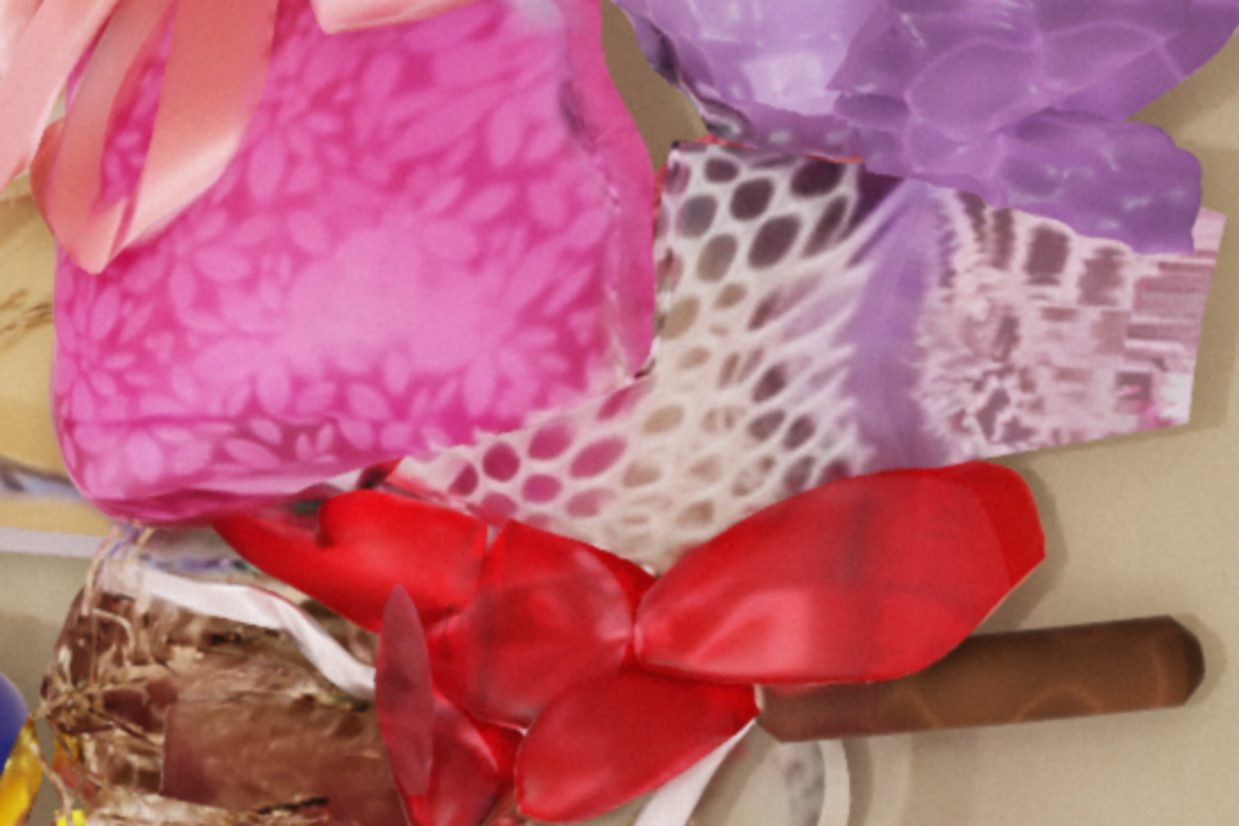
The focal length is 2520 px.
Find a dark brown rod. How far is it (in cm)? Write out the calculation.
Position in the image: (1147, 659)
Endpoints: (756, 704), (1202, 657)
Apparent size = √((1202 - 756)² + (704 - 657)²) = 448 px
True size ≈ 12.9 cm
Distance from the camera = focal length · true size / apparent size = 2520 · 12.9 / 448 = 72.6 cm
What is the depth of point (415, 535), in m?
0.772
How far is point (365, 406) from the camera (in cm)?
77.6
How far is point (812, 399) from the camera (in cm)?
75.7
